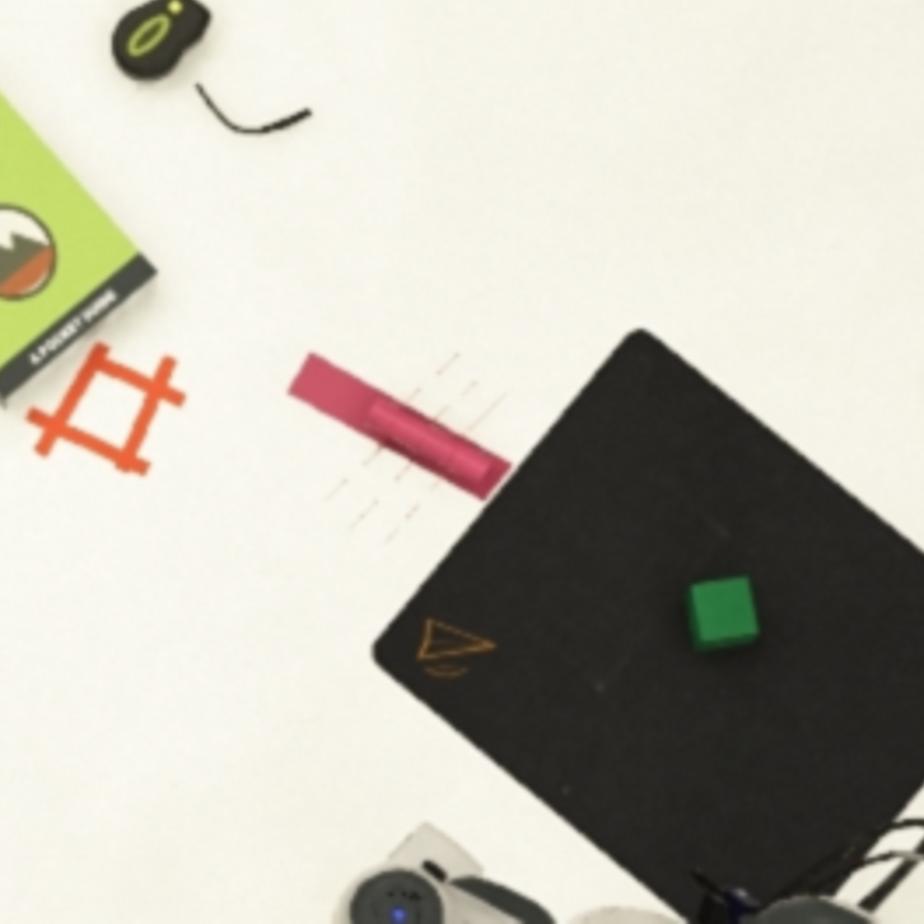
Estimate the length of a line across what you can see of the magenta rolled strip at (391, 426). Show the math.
Real span ~ 20.2 cm
Opposite edges: (287, 388), (510, 470)
Span in pixels = sqrt((510 - 287)**2 + (470 - 388)**2) = 238 px
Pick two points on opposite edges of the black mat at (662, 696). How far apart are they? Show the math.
Real span ~ 37.0 cm
Opposite edges: (563, 818), (838, 483)
Span in pixels = sqrt((838 - 563)**2 + (818 - 483)**2) = 433 px
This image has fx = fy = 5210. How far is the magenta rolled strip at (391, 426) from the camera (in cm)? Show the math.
Depth = focal length * real span / span in pixels = 5210 * 20.2 / 238 = 442.2 cm
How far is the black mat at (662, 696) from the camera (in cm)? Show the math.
Depth = focal length * real span / span in pixels = 5210 * 37.0 / 433 = 445.2 cm
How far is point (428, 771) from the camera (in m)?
4.352
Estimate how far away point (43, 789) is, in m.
4.352
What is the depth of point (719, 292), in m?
4.450
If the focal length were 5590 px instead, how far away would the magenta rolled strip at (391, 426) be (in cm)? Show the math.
Depth = focal length * real span / span in pixels = 5590 * 20.2 / 238 = 474.4 cm
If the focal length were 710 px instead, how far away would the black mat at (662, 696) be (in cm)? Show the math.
Depth = focal length * real span / span in pixels = 710 * 37.0 / 433 = 60.7 cm
